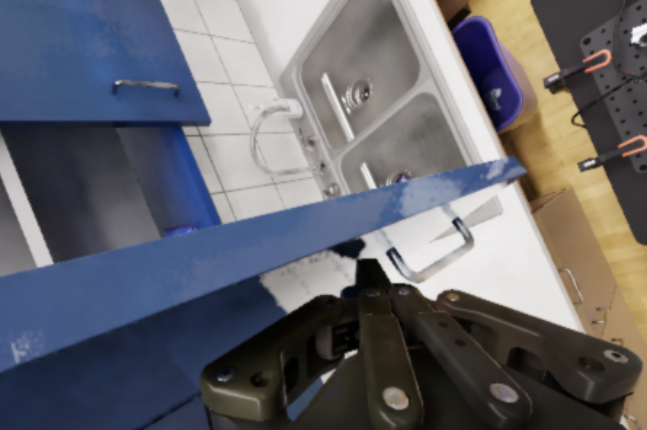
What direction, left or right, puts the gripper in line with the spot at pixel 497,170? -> right
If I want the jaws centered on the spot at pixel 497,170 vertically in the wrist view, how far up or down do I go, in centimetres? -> up: 4.7 centimetres
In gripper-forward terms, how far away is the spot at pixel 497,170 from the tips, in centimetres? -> approximately 7.9 centimetres
